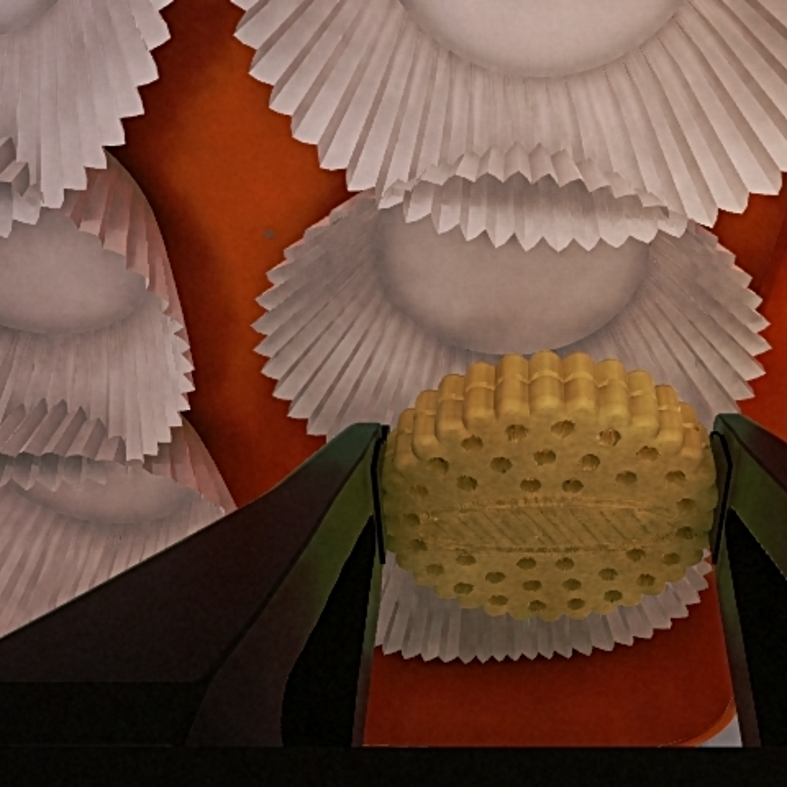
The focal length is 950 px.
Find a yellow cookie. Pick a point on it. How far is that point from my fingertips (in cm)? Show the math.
Where the fingertips would meet: at (547, 459), depth ≈ 14.0 cm
Yellow cookie: at (587, 500), depth ≈ 13.1 cm
Ahead = object depth − fingertip depth = 13.1 − 14.0 = -0.9 cm
Right of the fingertips ≈ 0.5 cm
Down from the fingertips ≈ 0.5 cm
Distance = √(ahead² + right² + down²) = √((-0.9)² + 0.5² + 0.5²) = 1.1 cm
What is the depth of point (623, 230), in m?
0.135
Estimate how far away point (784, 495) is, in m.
0.103
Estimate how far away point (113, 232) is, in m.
0.139
